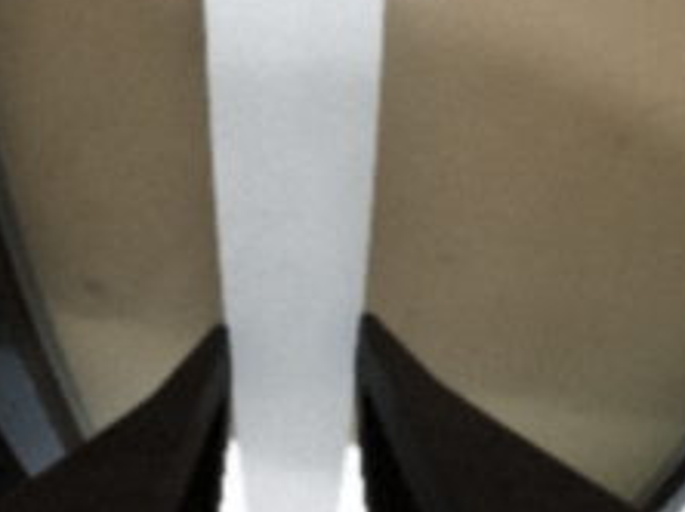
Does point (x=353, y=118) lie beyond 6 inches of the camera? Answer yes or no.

no

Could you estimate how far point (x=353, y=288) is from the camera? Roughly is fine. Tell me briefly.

Estimated at 4 inches.

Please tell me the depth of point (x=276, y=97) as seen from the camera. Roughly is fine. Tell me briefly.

I'd estimate 3 inches.

